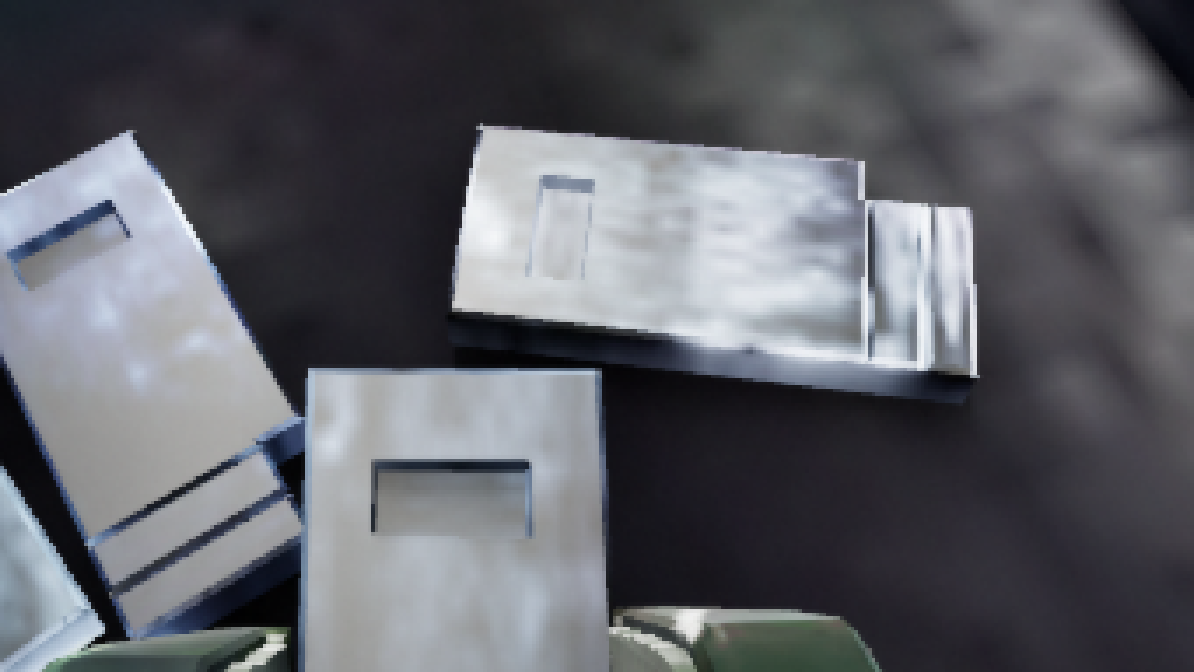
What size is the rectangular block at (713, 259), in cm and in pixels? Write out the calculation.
True size ≈ 4.1 cm
Opposite edges: (462, 230), (973, 290)
Apparent size = sqrt((973 - 462)^2 + (290 - 230)^2) = 515 px
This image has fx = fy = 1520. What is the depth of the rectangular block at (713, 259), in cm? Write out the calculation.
Depth = focal length * true size / apparent size = 1520 * 4.1 / 515 = 12.1 cm
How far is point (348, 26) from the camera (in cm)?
14.9
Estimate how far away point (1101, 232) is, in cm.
13.0
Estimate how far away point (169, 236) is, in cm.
13.0
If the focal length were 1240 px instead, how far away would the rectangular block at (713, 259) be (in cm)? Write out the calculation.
Depth = focal length * true size / apparent size = 1240 * 4.1 / 515 = 9.9 cm
